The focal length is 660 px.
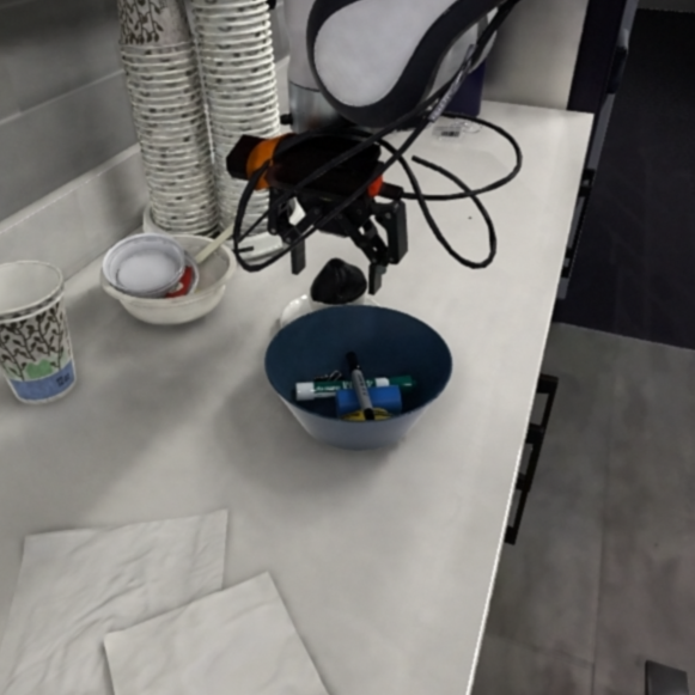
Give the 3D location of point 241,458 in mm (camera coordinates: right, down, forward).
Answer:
(-98, 102, 612)

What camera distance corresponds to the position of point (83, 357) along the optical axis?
2.390 feet

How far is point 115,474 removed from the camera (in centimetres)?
59.6

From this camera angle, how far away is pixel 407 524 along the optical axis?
0.555 metres

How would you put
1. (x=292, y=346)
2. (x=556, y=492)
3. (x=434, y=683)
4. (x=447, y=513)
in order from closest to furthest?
(x=434, y=683) → (x=447, y=513) → (x=292, y=346) → (x=556, y=492)

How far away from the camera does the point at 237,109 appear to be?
2.623 feet

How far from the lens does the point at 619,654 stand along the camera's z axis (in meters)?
1.341

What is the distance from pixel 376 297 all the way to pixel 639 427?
132.9cm

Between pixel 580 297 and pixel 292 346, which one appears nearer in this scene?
pixel 292 346

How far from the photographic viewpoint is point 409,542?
541 millimetres

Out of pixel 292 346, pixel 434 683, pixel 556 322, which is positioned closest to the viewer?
pixel 434 683

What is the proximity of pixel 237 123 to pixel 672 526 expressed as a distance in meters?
1.397

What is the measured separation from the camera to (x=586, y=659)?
1.333 meters

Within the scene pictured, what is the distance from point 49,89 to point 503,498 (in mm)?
683

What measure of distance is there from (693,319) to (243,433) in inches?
82.87

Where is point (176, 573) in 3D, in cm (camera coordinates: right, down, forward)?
(-13.2, 17.5, 51.6)

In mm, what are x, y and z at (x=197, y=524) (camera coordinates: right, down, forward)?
(-124, 147, 552)

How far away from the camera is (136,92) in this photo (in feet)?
2.615

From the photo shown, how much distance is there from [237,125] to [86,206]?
0.226m

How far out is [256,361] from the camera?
0.725 m

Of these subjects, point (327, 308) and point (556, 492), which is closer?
point (327, 308)

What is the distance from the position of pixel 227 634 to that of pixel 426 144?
1001 mm

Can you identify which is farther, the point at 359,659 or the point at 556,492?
the point at 556,492
